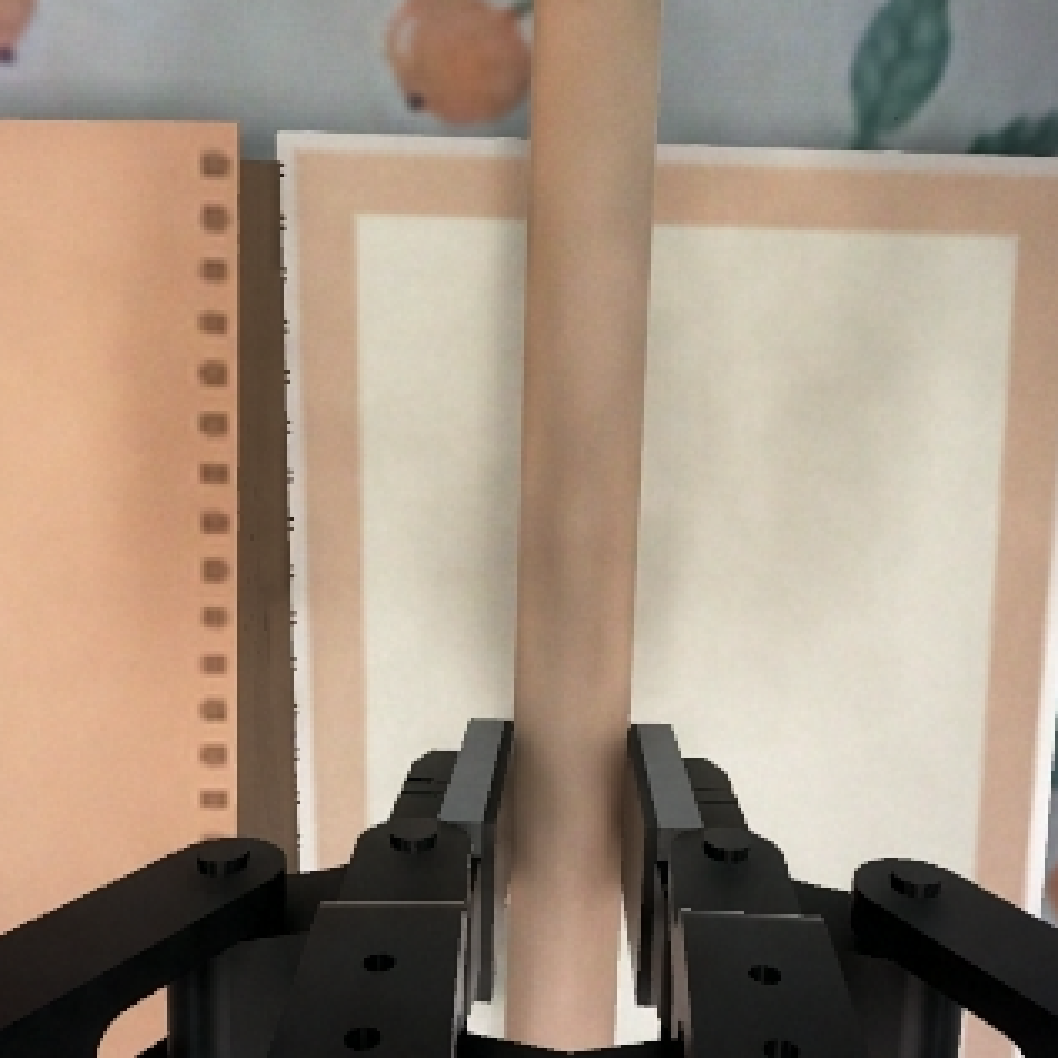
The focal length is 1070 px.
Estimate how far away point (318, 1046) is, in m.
0.07
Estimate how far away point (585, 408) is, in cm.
13.6
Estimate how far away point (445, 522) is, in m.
0.19
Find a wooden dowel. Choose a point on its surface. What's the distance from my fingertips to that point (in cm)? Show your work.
Where the fingertips would meet: pixel (567, 805), depth: about 15.0 cm
Wooden dowel: pixel (605, 205), depth: about 13.2 cm
Forward = object depth - fingertip depth = 13.2 - 15.0 = -1.8 cm
Right of the fingertips: about 0.5 cm
Down from the fingertips: about -7.9 cm
Distance = sqrt(forward^2 + right^2 + down^2) = sqrt((-1.8)^2 + 0.5^2 + (-7.9)^2) = 8.1 cm
